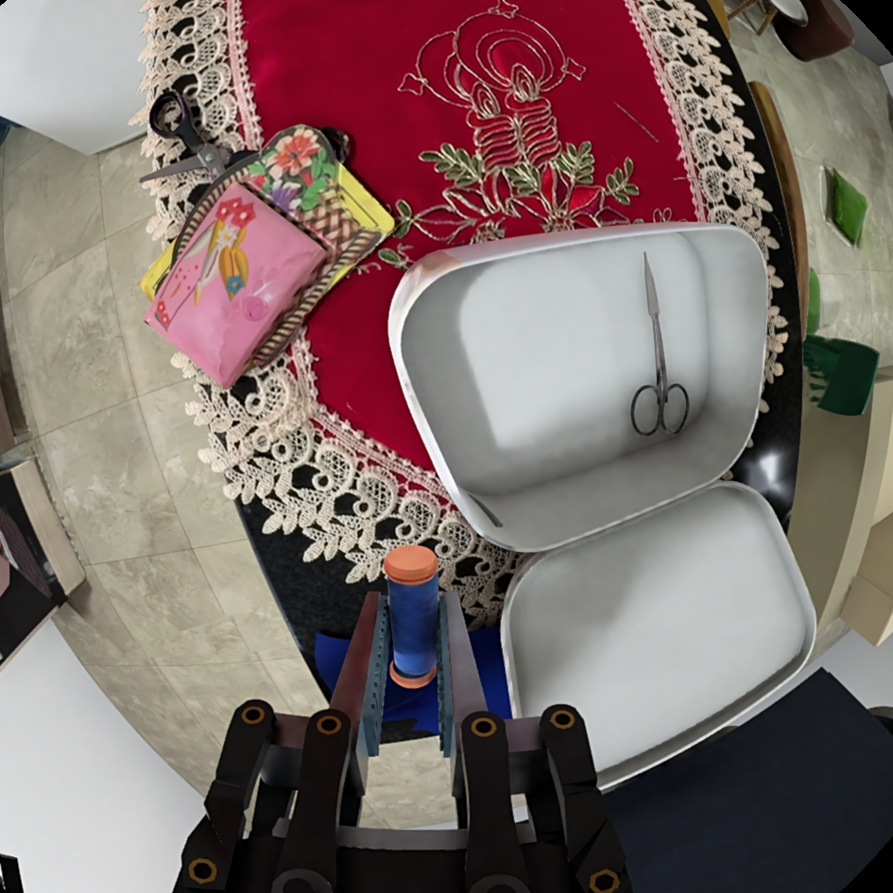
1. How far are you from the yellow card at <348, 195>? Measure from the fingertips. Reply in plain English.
About 7.5 inches straight-line.
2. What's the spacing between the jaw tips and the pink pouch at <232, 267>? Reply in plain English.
Estimated at 6.7 inches.
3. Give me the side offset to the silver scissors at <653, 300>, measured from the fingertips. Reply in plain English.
Just about 5.1 inches to the right.
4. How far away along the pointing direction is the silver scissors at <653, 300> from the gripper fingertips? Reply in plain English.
Close to 3.1 inches.
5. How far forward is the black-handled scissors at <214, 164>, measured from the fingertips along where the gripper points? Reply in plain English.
I'd say 2.5 inches.
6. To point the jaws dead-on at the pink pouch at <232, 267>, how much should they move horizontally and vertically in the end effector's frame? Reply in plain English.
Move 3.2 inches to the left and 5.5 inches up.
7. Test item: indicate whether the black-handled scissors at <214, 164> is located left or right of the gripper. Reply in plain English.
Confirmed: left.
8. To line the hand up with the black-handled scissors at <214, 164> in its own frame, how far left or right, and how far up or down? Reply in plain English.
Aligning the claw with the black-handled scissors at <214, 164> in the gripper's frame takes 4.0 inches to the left and 7.9 inches up.
